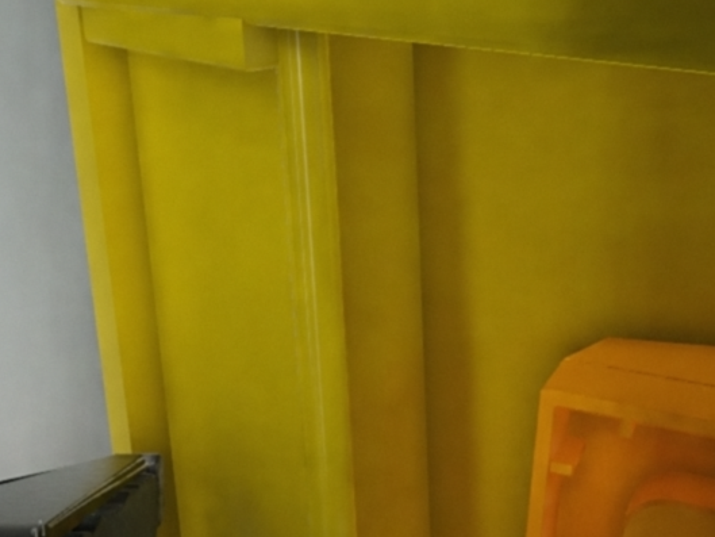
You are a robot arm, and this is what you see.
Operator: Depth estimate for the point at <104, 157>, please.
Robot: 0.080 meters
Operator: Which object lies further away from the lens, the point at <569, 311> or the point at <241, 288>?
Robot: the point at <569, 311>
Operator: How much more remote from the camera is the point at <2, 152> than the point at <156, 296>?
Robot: 0.027 meters
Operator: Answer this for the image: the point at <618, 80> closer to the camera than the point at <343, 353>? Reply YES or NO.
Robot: NO
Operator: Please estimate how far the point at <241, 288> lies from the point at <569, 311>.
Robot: 0.046 meters
